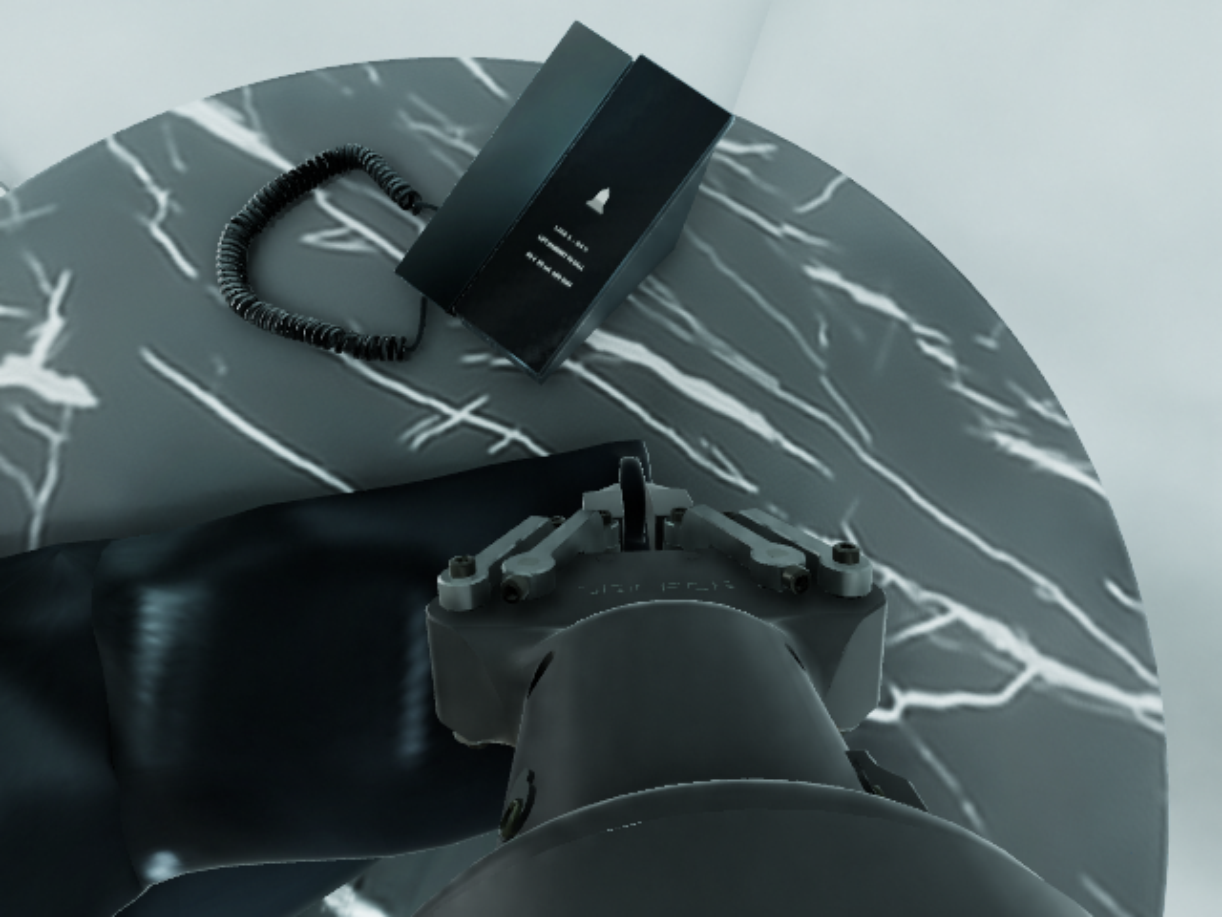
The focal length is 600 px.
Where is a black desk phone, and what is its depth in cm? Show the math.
Location: (613, 161)
Endpoints: (505, 356), (700, 91)
Apparent size = √((700 − 505)² + (356 − 91)²) = 329 px
Actual size ≈ 19.5 cm
Depth = focal length × actual size / apparent size = 600 × 19.5 / 329 = 35.6 cm
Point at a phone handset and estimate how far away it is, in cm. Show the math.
Location: (484, 213)
Endpoints: (424, 294), (603, 38)
Apparent size = √((603 − 424)² + (294 − 38)²) = 312 px
Actual size ≈ 18.9 cm
Depth = focal length × actual size / apparent size = 600 × 18.9 / 312 = 36.3 cm
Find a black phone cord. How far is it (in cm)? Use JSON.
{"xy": [252, 224], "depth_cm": 38.9}
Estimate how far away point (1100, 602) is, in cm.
38.1
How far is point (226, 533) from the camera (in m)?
0.250
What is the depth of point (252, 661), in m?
0.241
